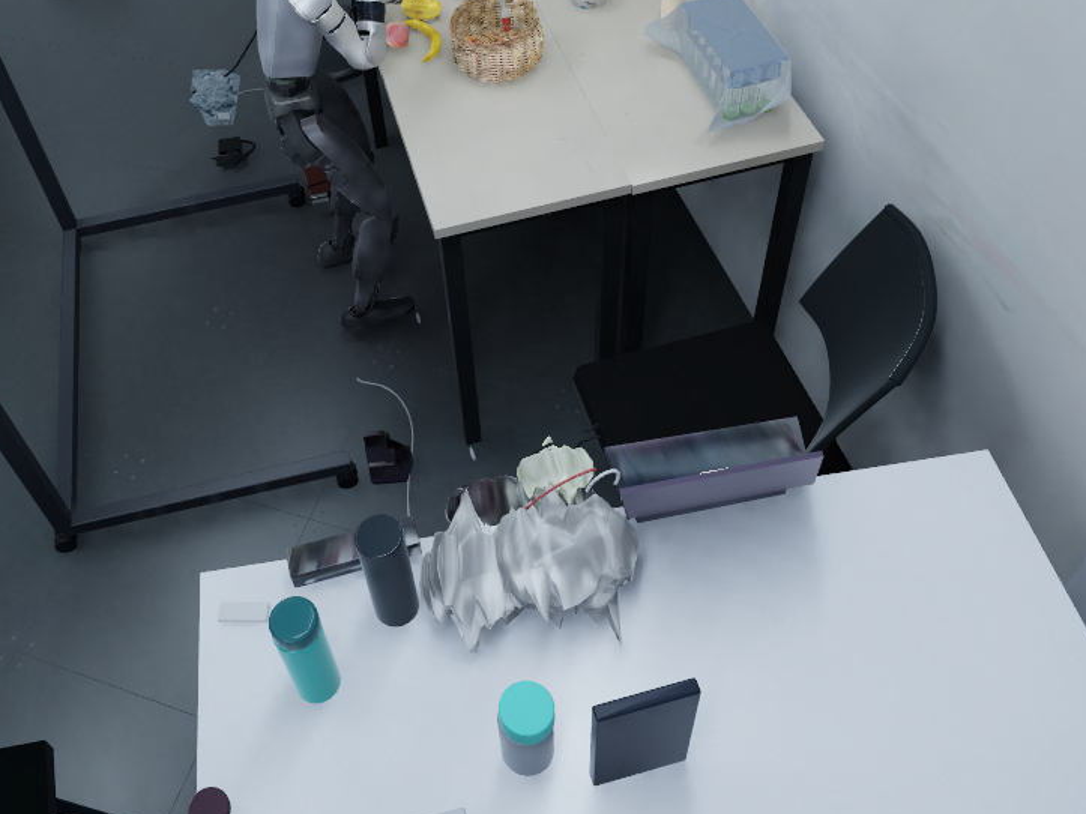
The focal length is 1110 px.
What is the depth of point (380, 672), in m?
1.60
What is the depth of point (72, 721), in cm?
236.7
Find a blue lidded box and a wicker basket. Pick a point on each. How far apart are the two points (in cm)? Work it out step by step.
Blue lidded box: at (723, 53), depth ≈ 221.4 cm
Wicker basket: at (520, 57), depth ≈ 239.1 cm
Difference in the image plane ≈ 38.9 cm
Depth difference = 239.1 - 221.4 = 17.7 cm
Straight-line distance = √(difference in the image plane² + depth difference²) = √(38.9² + 17.7²) = 42.7 cm
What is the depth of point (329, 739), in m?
1.54
